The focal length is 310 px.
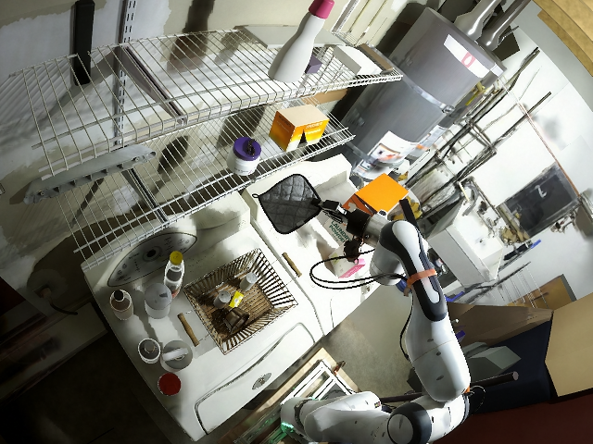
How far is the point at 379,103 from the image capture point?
1495 mm

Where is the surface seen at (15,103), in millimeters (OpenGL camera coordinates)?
(-619, 262, -436)

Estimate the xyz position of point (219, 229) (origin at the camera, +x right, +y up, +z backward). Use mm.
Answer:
(-291, -30, -1129)

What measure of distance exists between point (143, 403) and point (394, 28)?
2551mm

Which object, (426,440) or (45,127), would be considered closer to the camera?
(426,440)

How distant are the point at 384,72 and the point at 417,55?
45.0 cm

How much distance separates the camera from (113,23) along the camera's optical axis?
0.490 metres

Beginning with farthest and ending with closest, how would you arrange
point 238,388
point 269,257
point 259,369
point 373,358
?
point 373,358 > point 269,257 > point 259,369 > point 238,388

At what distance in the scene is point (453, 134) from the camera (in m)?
2.271

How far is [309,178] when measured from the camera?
139.3cm

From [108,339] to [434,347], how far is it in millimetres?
1761

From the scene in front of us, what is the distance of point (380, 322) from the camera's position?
241.9cm

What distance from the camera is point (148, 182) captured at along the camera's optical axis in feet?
3.683

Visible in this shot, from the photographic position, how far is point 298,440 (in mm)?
964

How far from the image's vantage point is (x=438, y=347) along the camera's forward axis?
53.0cm

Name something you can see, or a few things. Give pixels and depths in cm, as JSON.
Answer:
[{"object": "pot holder", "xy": [286, 212], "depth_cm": 90.8}, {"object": "black-capped bottle", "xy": [124, 309], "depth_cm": 77.7}, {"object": "slatted basket", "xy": [257, 319], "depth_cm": 106.5}, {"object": "orange box", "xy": [288, 135], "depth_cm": 104.4}, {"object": "white appliance", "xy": [280, 358], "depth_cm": 107.7}]

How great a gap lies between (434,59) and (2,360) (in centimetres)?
273.7

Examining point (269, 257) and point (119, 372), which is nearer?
point (269, 257)
